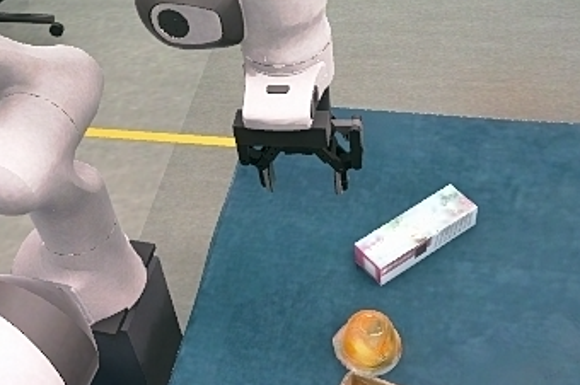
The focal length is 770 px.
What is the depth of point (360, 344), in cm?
101.2
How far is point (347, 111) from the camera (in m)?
1.405
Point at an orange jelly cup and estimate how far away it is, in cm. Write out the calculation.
Location: (376, 338)
Edge pixels: (348, 323), (392, 367)
Size in pixels = √((392 - 348)² + (367 - 323)²) = 62 px
True size ≈ 8.5 cm
Depth = focal length · true size / size in pixels = 770 · 8.5 / 62 = 105.6 cm
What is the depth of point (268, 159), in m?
0.846
